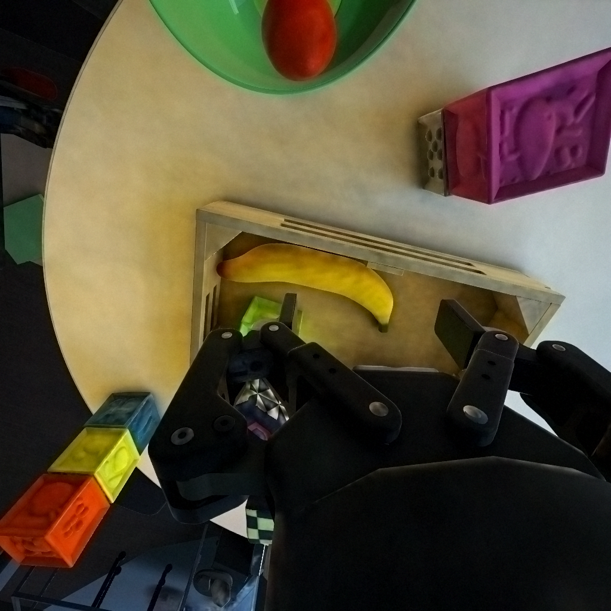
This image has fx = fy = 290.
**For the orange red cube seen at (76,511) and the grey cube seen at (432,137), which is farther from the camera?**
the orange red cube

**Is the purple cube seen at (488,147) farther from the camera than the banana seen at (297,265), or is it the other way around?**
the banana

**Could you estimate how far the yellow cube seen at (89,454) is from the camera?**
about 30.8 centimetres

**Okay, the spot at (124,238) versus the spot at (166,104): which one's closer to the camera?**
the spot at (166,104)

